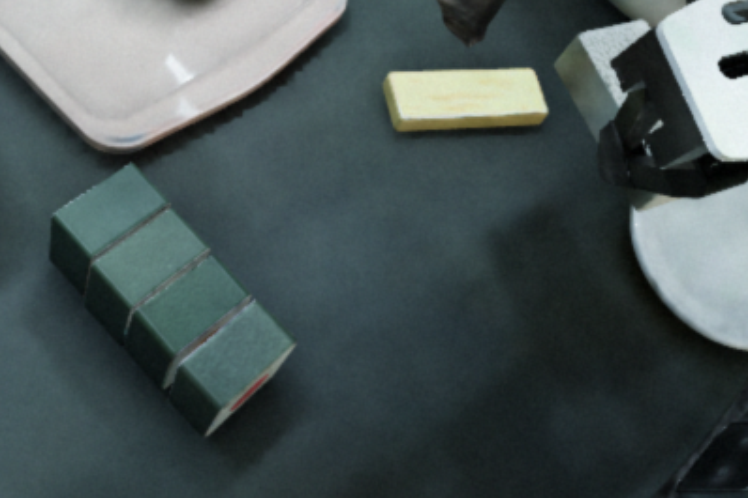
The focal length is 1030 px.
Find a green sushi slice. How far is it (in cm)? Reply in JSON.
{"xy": [230, 361], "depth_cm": 34.9}
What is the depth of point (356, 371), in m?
0.40
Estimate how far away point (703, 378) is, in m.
0.45
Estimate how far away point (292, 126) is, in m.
0.45
